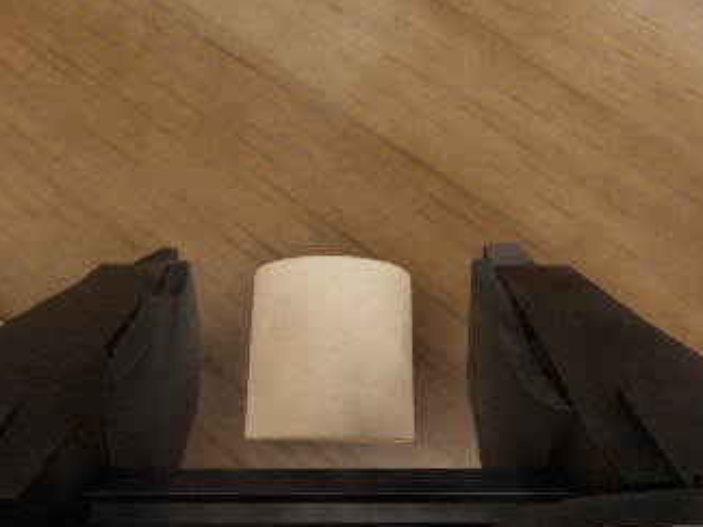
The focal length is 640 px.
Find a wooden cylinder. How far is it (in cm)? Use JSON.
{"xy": [363, 350], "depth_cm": 10.5}
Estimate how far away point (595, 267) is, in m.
0.139
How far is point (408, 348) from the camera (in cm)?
11.3
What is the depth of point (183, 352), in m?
0.082
